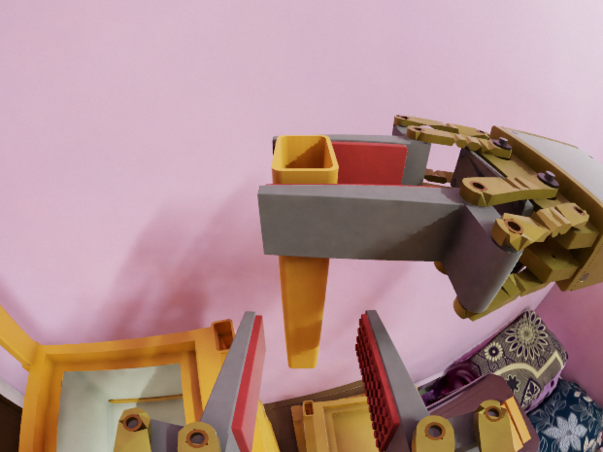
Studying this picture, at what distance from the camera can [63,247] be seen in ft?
0.718

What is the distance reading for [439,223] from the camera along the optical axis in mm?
75

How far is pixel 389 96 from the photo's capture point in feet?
0.730

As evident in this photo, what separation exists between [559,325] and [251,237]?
4.820ft

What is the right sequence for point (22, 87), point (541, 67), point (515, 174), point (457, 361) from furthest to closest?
point (457, 361)
point (541, 67)
point (22, 87)
point (515, 174)

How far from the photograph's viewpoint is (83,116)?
160mm

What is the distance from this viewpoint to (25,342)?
0.586ft

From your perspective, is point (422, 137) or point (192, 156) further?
point (192, 156)

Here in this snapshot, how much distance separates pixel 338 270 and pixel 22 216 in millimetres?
380

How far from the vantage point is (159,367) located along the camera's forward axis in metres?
0.278

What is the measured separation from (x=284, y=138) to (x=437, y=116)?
0.219 m

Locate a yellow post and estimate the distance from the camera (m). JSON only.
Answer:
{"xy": [298, 293], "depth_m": 0.112}

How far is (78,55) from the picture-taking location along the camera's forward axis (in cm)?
13.1

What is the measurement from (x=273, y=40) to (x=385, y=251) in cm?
17.8

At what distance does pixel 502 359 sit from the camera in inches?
29.94

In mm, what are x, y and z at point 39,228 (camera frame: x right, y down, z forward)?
(-276, 4, 197)

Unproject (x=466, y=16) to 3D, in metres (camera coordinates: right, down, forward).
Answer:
(0.163, -0.206, 0.181)

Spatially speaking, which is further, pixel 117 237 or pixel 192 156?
pixel 117 237
